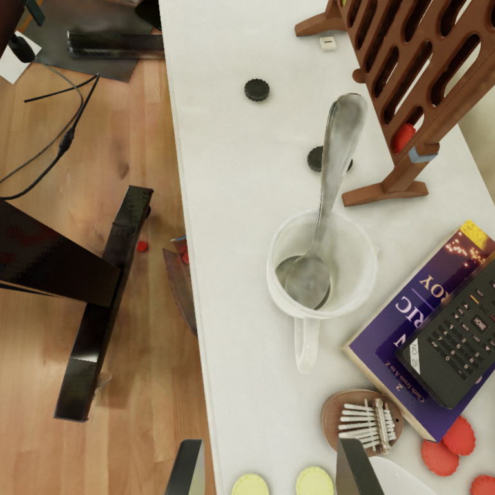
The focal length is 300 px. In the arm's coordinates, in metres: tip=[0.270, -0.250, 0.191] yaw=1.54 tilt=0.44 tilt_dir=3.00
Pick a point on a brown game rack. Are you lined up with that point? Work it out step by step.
Brown game rack: pixel (374, 43)
Going straight down, the gripper lands at: (251, 386)
Gap right in the image ≈ 0.127 m
Gap up in the image ≈ 0.348 m
Image right, in the arm's axes = (cos(yaw), sin(yaw)) = (cos(1.54), sin(1.54)) = (0.031, 1.000)
Image up, in the arm's axes = (-sin(yaw), cos(yaw)) = (-1.000, 0.031)
Move = gap right * image right + gap up * image up = 0.127 * (0.031, 1.000) + 0.348 * (-1.000, 0.031) = (-0.344, 0.138) m
Target = tip + move = (0.270, -0.250) + (-0.344, 0.138) = (-0.074, -0.112) m
Distance to move = sqrt((-0.344)^2 + 0.138^2) = 0.371 m
Lined up (within 0.02 m)? 0.371 >= 0.02, so no
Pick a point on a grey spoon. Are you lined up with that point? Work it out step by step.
Grey spoon: pixel (339, 147)
Going straight down, the gripper lands at: (251, 386)
Gap right in the image ≈ 0.051 m
Gap up in the image ≈ 0.160 m
Image right, in the arm's axes = (cos(yaw), sin(yaw)) = (cos(1.54), sin(1.54)) = (0.031, 1.000)
Image up, in the arm's axes = (-sin(yaw), cos(yaw)) = (-1.000, 0.031)
Move = gap right * image right + gap up * image up = 0.051 * (0.031, 1.000) + 0.160 * (-1.000, 0.031) = (-0.158, 0.056) m
Target = tip + move = (0.270, -0.250) + (-0.158, 0.056) = (0.112, -0.194) m
Distance to move = sqrt((-0.158)^2 + 0.056^2) = 0.168 m
Lined up (within 0.02 m)? 0.168 >= 0.02, so no
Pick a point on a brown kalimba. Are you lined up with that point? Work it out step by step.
Brown kalimba: pixel (380, 423)
Going straight down, the gripper lands at: (251, 386)
Gap right in the image ≈ 0.109 m
Gap up in the image ≈ -0.027 m
Image right, in the arm's axes = (cos(yaw), sin(yaw)) = (cos(1.54), sin(1.54)) = (0.031, 1.000)
Image up, in the arm's axes = (-sin(yaw), cos(yaw)) = (-1.000, 0.031)
Move = gap right * image right + gap up * image up = 0.109 * (0.031, 1.000) + (-0.027) * (-1.000, 0.031) = (0.030, 0.108) m
Target = tip + move = (0.270, -0.250) + (0.030, 0.108) = (0.300, -0.142) m
Distance to move = sqrt(0.030^2 + 0.108^2) = 0.112 m
Lined up (within 0.02 m)? 0.112 >= 0.02, so no
